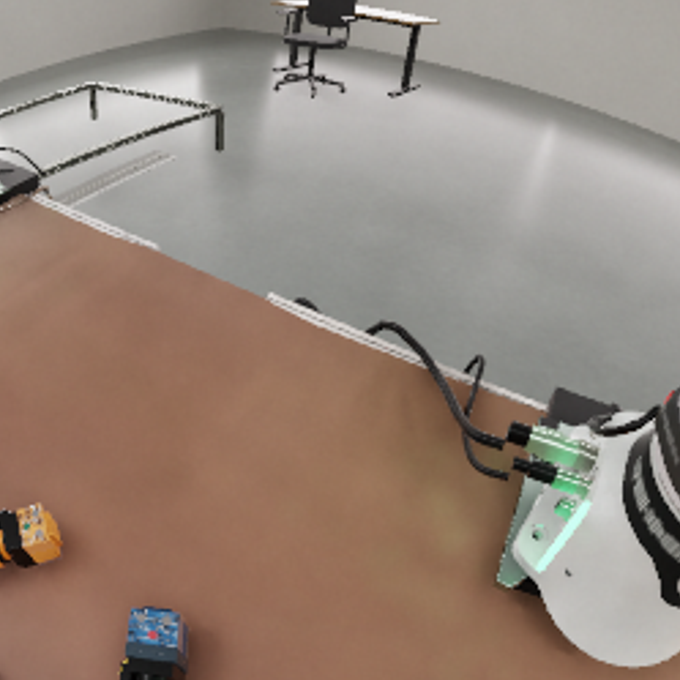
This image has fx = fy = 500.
- is the spot at pixel (495, 454) closer than 110 centimeters to the camera
= yes
- From the camera, how far is the push button located at (159, 659)? I need it in cm.
= 25.6
- So how far away from us is the spot at pixel (140, 408) in this picture? I need it in cm.
= 44.5
- How far off is the push button located at (159, 659) from the spot at pixel (656, 490)? I need it in cm.
= 30.2
